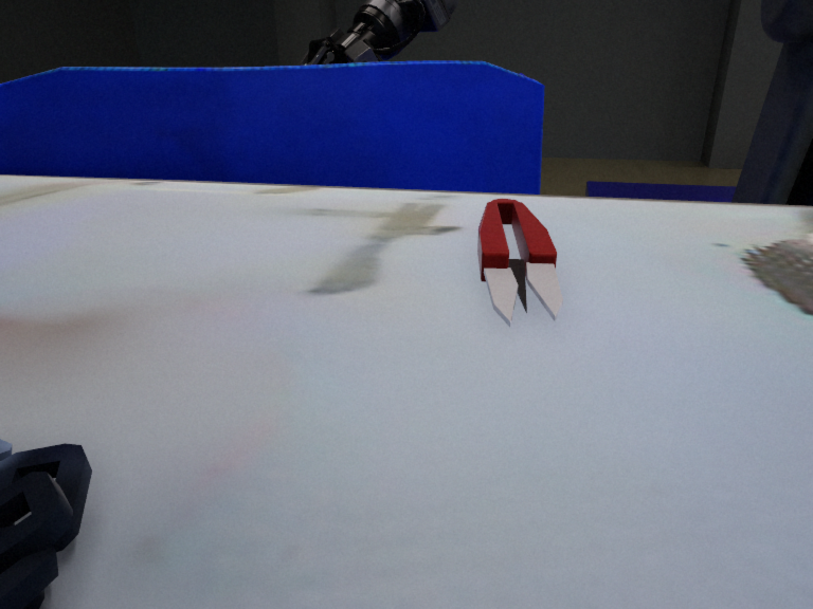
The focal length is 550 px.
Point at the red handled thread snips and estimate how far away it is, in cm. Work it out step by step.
Location: (543, 276)
Endpoints: (479, 266), (556, 255)
Apparent span = √((556 − 479)² + (266 − 255)²) = 78 px
Actual span ≈ 2.1 cm
Distance = focal length × actual span / apparent span = 550 × 2.1 / 78 = 14.8 cm
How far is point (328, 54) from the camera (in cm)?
67.2
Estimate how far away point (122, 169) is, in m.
0.37
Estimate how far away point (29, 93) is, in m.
0.36
